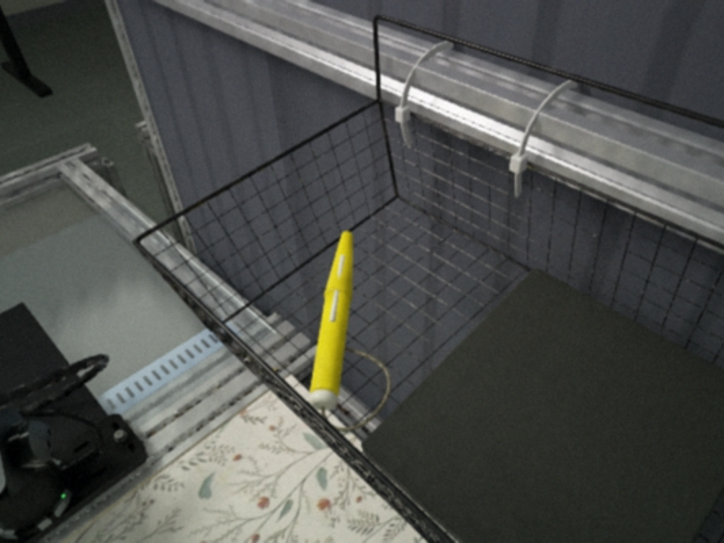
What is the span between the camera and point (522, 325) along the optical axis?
0.276 m

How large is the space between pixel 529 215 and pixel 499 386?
0.112 m

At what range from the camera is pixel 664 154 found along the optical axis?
8.55 inches

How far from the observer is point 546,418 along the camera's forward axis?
0.243 metres

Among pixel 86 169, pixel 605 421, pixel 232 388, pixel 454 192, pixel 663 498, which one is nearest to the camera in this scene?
pixel 663 498

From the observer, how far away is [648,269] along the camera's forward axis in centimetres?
27.9

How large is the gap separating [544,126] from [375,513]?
0.398 metres

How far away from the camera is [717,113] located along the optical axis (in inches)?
8.68

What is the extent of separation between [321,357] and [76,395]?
0.451 meters

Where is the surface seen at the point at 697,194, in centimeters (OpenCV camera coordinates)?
(13.0, -3.0, 21.2)

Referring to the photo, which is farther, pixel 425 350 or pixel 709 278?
pixel 425 350

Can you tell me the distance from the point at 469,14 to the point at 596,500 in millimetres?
236

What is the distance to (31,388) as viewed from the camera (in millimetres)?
421

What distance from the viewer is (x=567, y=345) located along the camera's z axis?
0.265 meters

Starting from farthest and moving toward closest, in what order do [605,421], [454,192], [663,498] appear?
[454,192]
[605,421]
[663,498]

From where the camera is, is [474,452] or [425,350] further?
[425,350]

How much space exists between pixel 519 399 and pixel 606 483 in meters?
0.048

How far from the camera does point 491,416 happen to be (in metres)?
0.247

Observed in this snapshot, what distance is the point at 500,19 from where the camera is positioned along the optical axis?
27.1 cm

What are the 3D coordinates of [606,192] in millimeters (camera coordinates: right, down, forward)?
(107, -35, 241)

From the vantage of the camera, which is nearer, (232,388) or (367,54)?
(367,54)

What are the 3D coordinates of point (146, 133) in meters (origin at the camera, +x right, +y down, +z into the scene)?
(-0.423, -0.270, 1.090)

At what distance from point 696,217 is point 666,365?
0.073 meters
